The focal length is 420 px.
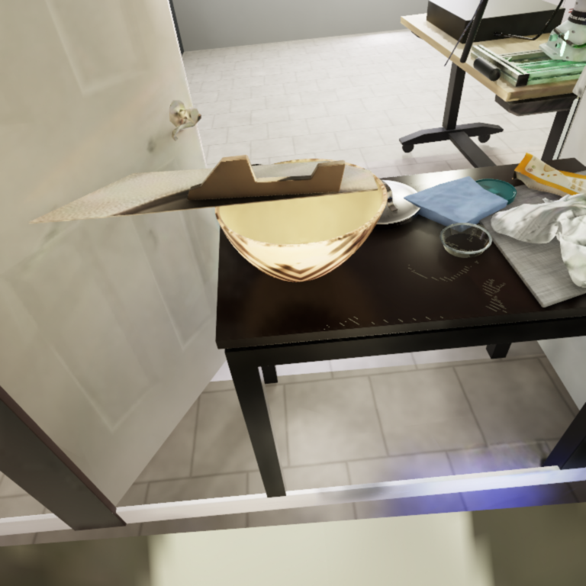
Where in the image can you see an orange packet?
(560, 184)

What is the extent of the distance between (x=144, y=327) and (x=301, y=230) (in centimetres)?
55.3

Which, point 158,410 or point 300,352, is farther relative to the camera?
point 158,410

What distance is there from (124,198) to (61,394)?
19.51 inches

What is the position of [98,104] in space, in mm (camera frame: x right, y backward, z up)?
(-398, -867, 386)

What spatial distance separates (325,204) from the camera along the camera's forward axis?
861mm

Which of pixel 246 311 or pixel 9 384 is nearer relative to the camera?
pixel 246 311

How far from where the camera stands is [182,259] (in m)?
1.236

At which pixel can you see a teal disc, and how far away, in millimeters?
(508,190), 950 millimeters

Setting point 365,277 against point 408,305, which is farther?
point 365,277

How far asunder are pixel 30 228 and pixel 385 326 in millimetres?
684

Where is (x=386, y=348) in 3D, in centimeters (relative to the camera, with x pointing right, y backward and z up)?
(16.7, -75.9, -9.9)

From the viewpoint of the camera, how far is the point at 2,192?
74.5cm

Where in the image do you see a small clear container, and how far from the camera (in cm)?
(456, 244), 85.3 cm

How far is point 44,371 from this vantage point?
0.910m

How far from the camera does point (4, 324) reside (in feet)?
2.647

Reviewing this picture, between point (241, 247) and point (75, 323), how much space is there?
0.508 m

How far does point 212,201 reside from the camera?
0.743 meters

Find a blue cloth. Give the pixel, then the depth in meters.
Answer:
(435,203), 0.920 meters

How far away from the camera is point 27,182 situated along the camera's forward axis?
0.778 metres

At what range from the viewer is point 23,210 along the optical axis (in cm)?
78.5
